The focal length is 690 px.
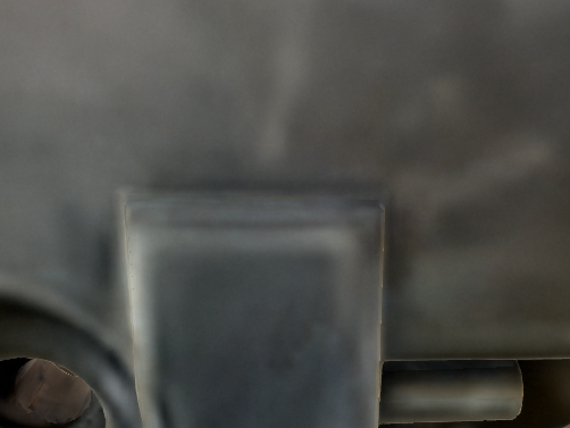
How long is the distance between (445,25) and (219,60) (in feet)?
0.057

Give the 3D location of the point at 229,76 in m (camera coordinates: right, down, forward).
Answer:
(-0.004, -0.011, 0.054)

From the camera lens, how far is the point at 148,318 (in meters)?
0.058

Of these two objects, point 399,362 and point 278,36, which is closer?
point 278,36

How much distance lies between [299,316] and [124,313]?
0.016m

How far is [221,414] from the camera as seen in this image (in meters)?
0.062

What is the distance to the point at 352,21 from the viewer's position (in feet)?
0.172

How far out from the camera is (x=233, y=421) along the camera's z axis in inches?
2.44

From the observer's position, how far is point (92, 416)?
73 mm

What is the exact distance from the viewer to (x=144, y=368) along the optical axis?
2.37 inches

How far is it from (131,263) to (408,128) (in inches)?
0.99

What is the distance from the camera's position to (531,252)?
6.0cm

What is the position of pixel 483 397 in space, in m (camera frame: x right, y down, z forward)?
(0.020, 0.019, 0.071)

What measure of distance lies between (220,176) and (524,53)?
0.026 m

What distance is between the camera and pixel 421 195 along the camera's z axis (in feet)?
0.189

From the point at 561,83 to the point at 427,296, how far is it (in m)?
0.021

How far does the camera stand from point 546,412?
79 millimetres

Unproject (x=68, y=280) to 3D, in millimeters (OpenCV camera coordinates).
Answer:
(-19, 6, 61)
